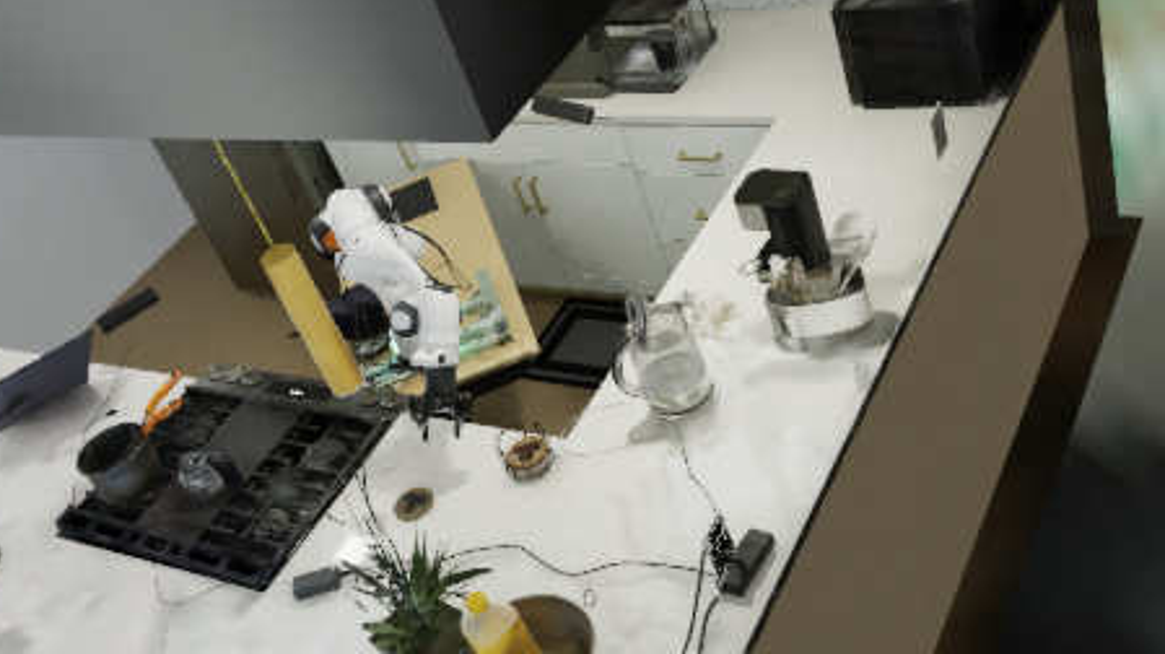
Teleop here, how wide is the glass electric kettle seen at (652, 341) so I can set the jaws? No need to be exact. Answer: My estimate is 0.2 m.
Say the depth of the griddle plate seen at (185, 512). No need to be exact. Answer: About 3.3 m from the camera.
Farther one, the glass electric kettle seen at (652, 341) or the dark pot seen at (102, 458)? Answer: The dark pot, I'd say.
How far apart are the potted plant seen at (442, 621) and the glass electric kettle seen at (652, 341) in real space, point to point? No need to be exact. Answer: That's roughly 0.8 m.
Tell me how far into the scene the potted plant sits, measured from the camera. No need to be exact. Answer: That's 2.6 m.
